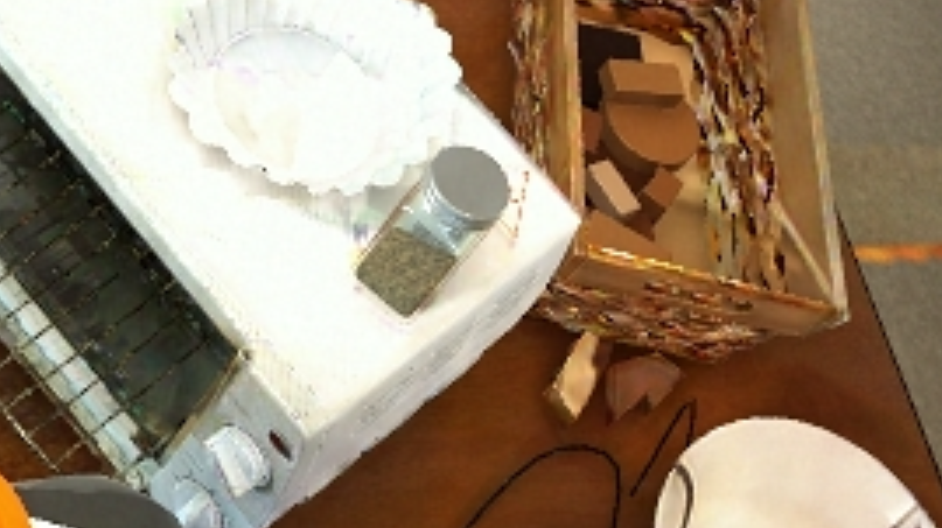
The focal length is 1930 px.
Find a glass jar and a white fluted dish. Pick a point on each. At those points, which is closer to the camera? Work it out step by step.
Glass jar: at (414, 260), depth ≈ 96.1 cm
White fluted dish: at (393, 92), depth ≈ 107.0 cm
Compare the depths: 96.1 < 107.0
Closer: glass jar
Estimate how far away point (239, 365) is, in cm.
96.2
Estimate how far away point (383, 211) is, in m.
1.036
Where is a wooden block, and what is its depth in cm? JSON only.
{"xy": [628, 375], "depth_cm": 127.6}
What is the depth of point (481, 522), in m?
1.192
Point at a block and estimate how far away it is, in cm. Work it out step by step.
Pixel: (635, 78)
Edges: (599, 80), (682, 86)
Apparent span = sqrt((682 - 599)^2 + (86 - 80)^2) = 83 px
Actual span ≈ 6.0 cm
Distance = focal length * actual span / apparent span = 1930 * 6.0 / 83 = 139.5 cm
